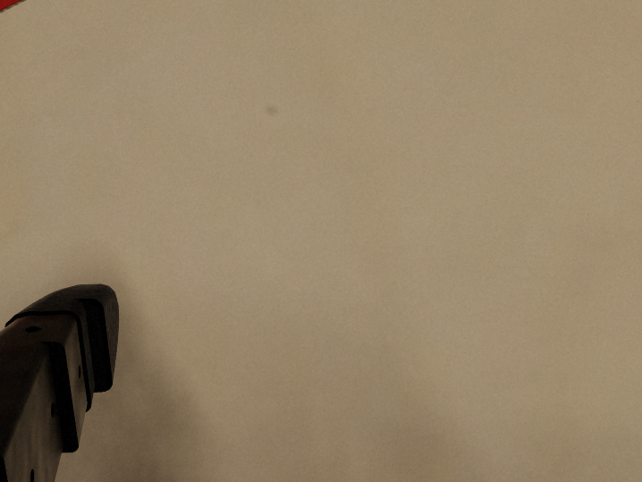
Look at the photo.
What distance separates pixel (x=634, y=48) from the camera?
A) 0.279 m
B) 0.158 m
B) 0.158 m
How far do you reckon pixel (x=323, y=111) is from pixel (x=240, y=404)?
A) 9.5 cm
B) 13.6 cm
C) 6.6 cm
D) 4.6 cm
D) 4.6 cm
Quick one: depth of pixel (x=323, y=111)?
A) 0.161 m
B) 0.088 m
A) 0.161 m
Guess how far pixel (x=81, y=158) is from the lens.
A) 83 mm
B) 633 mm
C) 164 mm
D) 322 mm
C) 164 mm
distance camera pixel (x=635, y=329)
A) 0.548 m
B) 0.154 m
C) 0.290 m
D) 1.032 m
B) 0.154 m
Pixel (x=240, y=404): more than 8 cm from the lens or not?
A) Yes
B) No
A) Yes
